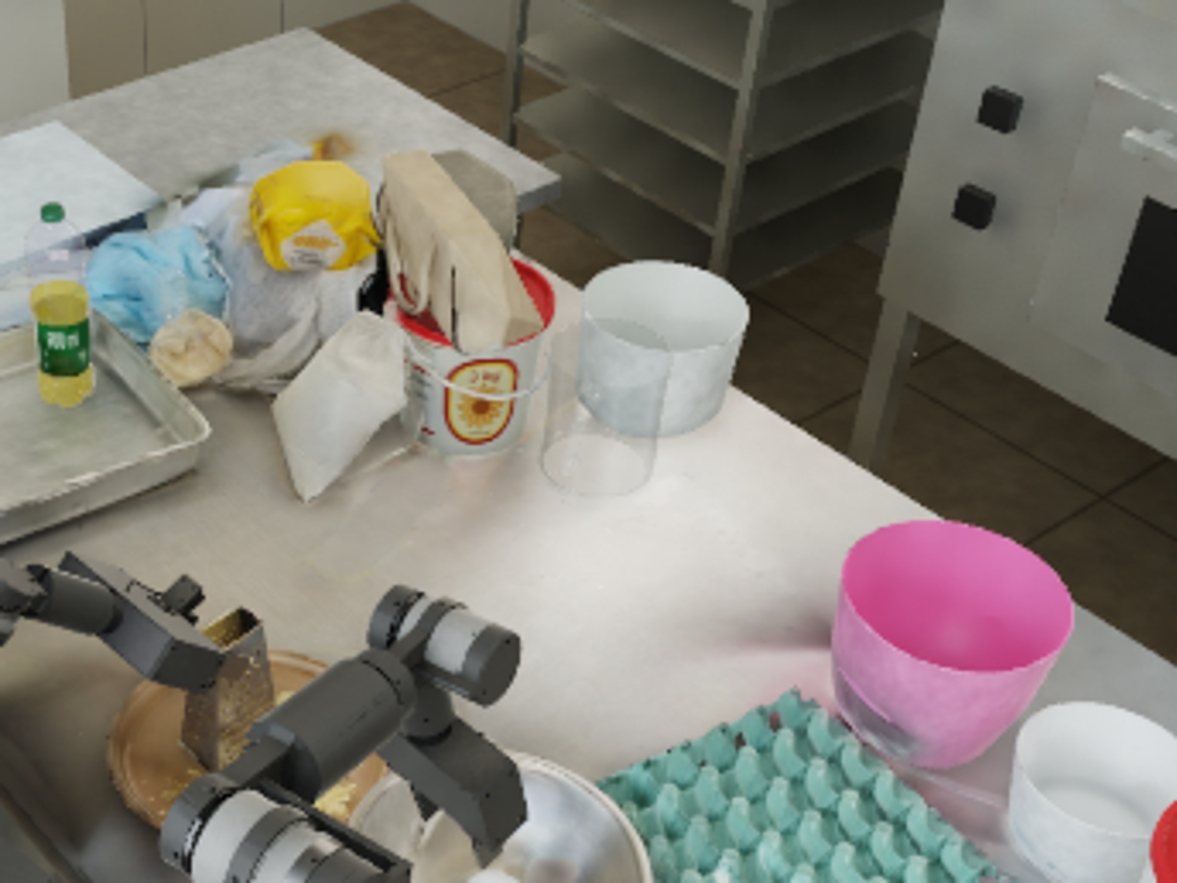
**Question:** Hey, how wide's the clear cylindrical container at (610, 374)?
**Answer:** Maybe 0.13 m.

**Question:** For a 0.5 m opening, is the pink plastic basin at (966, 617) narrow enough?
**Answer:** yes

**Question:** i wonder if the yellow bag at (306, 213) is wider than 0.1 m
**Answer:** yes

**Question:** Let me check the distance from the oil bottle at (63, 292) to the pink plastic basin at (966, 617).
**Answer:** I'd say 1.08 m.

